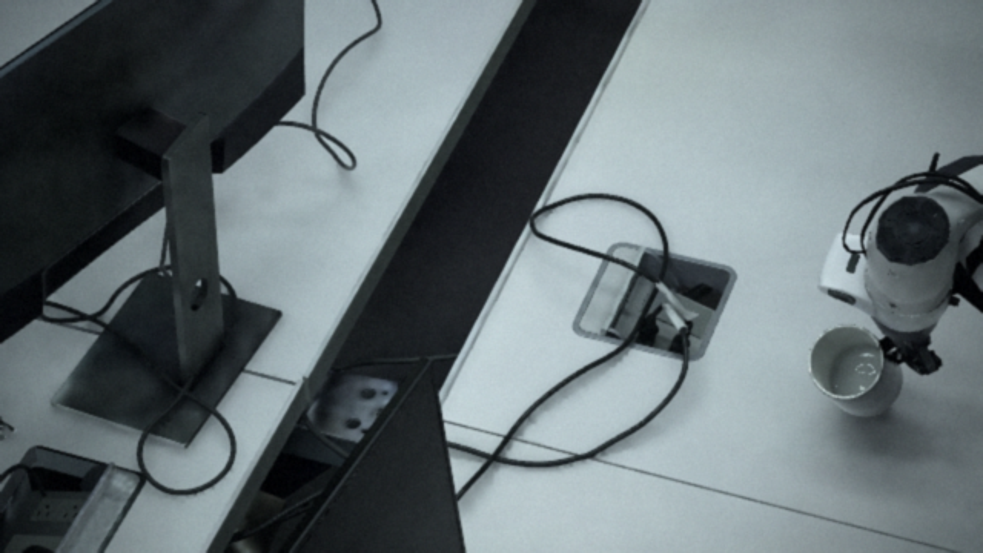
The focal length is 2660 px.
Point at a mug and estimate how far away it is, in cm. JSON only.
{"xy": [836, 367], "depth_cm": 293.2}
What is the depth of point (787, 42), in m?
3.417
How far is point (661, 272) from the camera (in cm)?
311.4
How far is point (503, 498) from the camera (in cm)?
288.5
